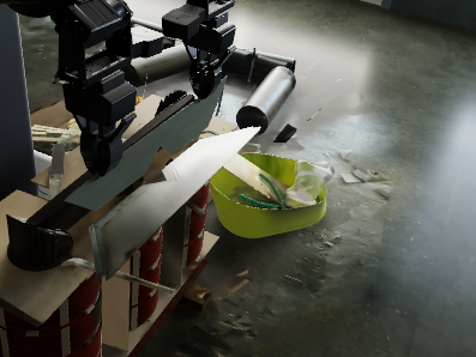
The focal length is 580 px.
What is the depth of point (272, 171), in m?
1.830
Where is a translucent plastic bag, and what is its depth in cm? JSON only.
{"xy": [309, 185], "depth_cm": 169.4}
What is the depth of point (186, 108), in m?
1.063
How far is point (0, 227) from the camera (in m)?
0.949
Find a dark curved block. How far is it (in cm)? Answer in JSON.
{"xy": [29, 242], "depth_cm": 87.4}
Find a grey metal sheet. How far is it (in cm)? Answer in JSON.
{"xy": [95, 191], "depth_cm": 87.0}
